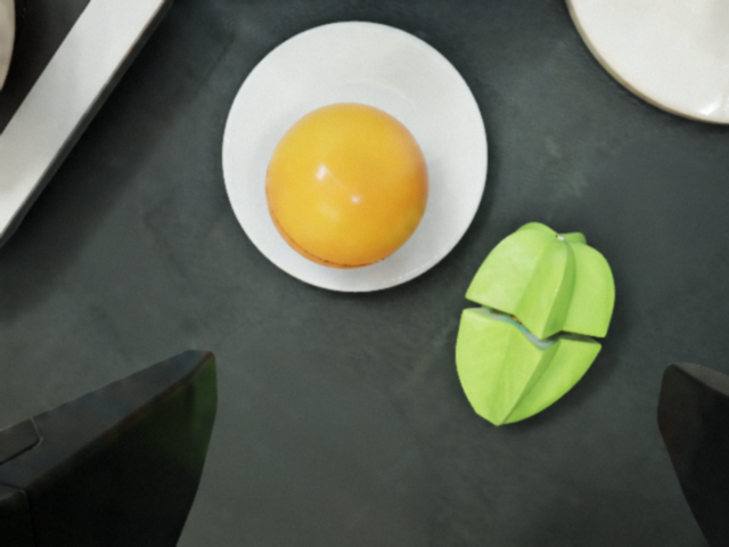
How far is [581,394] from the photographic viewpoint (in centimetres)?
29.1

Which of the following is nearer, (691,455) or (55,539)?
(55,539)

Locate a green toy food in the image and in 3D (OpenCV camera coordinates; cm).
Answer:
[532,277], at (5.8, 0.1, 25.0)

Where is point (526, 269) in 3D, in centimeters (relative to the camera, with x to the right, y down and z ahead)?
(5.7, -0.1, 25.2)

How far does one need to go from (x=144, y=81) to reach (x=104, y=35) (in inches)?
1.40

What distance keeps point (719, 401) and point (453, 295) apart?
19.6 centimetres

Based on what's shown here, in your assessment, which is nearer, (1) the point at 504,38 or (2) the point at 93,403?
(2) the point at 93,403

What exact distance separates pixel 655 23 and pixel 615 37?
1.4 centimetres

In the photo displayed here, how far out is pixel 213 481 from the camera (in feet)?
1.031

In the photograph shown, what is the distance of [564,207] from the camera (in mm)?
279

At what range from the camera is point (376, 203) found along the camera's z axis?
227mm

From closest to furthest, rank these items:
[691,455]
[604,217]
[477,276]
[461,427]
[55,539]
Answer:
[55,539] → [691,455] → [477,276] → [604,217] → [461,427]

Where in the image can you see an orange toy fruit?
(365,180)

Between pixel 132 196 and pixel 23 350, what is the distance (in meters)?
0.085

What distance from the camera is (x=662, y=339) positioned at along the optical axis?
0.284m

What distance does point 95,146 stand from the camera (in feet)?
0.966

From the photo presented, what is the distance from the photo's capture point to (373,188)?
227 mm

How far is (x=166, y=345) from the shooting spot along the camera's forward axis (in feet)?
1.003

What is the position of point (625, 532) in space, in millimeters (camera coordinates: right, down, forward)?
(108, 107, 299)
